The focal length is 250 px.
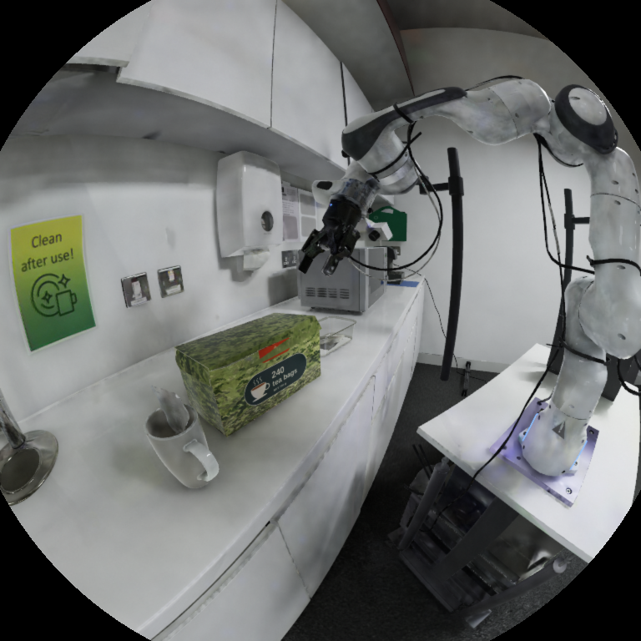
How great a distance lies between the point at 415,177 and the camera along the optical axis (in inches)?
15.92

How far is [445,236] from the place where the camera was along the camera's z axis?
1963 mm

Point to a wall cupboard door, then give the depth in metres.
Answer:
[306,68], 0.619 metres

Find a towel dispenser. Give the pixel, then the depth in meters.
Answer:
[259,193], 0.778 meters

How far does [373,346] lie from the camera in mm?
670

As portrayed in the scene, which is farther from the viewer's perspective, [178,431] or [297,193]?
[297,193]

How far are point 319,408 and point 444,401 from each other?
1.723 metres

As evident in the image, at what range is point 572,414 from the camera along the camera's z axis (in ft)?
0.874

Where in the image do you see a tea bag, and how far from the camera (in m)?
(177,413), 0.243 m

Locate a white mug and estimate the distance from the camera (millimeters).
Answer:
(180,461), 217 millimeters

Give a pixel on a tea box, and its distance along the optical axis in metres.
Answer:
(269, 372), 0.400 metres

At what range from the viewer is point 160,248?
61.2cm

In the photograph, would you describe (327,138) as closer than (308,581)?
No

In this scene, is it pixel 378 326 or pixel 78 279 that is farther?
pixel 378 326

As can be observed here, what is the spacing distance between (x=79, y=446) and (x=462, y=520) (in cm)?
100.1

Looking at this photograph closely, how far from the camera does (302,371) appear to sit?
0.476 m

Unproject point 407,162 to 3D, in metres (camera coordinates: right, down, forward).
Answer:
(0.163, -0.296, 0.383)

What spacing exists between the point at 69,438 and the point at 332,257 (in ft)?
2.070

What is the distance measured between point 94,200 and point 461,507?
4.394ft

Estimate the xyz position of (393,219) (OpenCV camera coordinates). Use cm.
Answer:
(65.4, -90.0, 204.8)

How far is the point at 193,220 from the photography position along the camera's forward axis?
698mm

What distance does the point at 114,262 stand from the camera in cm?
48.8
